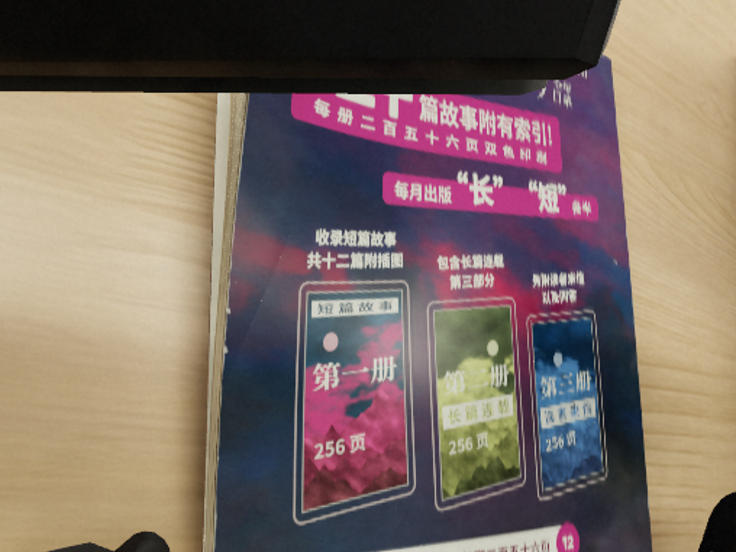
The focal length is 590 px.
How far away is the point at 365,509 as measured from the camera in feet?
0.530

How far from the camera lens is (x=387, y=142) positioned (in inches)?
7.61

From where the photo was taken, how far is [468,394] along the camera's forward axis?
19.3 cm

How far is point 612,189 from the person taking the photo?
0.877 feet

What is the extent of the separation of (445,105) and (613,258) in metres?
0.101

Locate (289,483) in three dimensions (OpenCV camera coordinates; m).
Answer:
(-0.021, 0.054, 0.149)

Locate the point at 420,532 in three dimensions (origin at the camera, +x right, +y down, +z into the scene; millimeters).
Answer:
(15, 76, 170)

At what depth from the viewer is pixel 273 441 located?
14.8 centimetres

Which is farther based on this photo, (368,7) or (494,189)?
(494,189)

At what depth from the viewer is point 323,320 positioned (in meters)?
0.165

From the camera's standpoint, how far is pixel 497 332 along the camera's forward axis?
207mm

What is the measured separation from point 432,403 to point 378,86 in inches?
6.37

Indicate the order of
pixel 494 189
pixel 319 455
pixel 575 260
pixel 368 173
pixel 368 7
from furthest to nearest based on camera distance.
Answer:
pixel 575 260
pixel 494 189
pixel 368 173
pixel 319 455
pixel 368 7

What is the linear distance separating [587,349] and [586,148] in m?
0.086

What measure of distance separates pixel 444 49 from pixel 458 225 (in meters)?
0.183

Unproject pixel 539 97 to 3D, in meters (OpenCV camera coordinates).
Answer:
(0.068, -0.070, 0.250)

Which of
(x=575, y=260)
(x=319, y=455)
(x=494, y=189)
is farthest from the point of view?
(x=575, y=260)

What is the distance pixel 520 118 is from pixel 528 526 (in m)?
0.151

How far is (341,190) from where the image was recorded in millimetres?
177

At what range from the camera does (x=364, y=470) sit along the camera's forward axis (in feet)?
0.539

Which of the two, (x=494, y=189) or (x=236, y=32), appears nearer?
(x=236, y=32)

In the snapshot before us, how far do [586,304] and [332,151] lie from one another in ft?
0.412

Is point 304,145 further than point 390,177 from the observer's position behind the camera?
No
